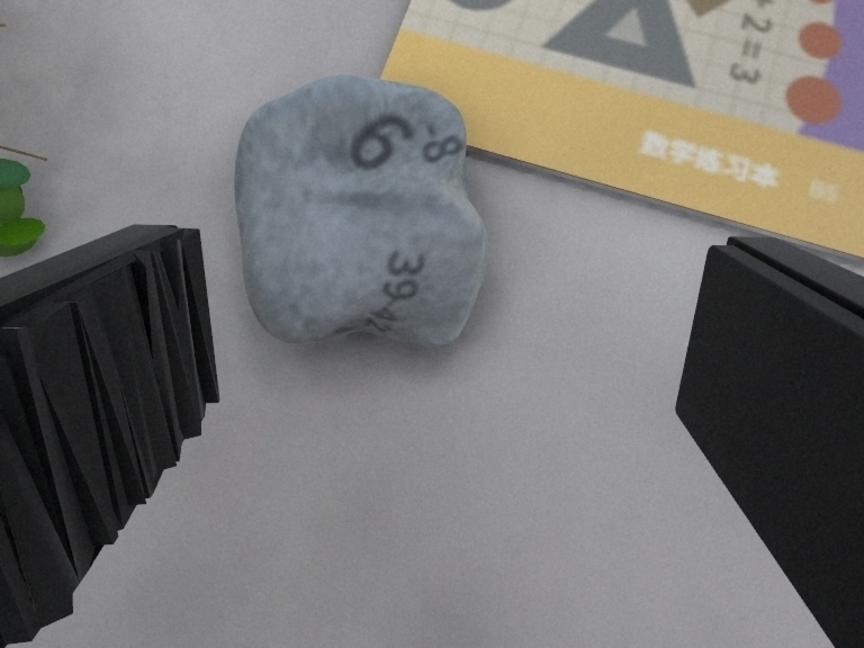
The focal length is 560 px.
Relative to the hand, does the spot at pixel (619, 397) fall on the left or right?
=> Easy: right.
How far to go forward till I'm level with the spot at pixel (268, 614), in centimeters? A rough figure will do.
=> Around 5 centimeters forward.
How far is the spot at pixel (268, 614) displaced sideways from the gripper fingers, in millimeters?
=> Should be 57 millimeters to the left.
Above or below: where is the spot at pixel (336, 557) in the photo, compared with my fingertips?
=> In the photo, the spot at pixel (336, 557) is below the fingertips.
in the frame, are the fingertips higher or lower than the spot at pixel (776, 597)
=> The fingertips are higher in the frame.
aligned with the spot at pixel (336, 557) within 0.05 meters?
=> no
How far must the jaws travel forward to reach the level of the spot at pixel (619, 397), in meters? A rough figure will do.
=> Estimated 0.10 meters.
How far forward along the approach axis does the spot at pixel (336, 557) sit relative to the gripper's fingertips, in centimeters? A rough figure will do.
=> 6 centimeters from the fingertips.
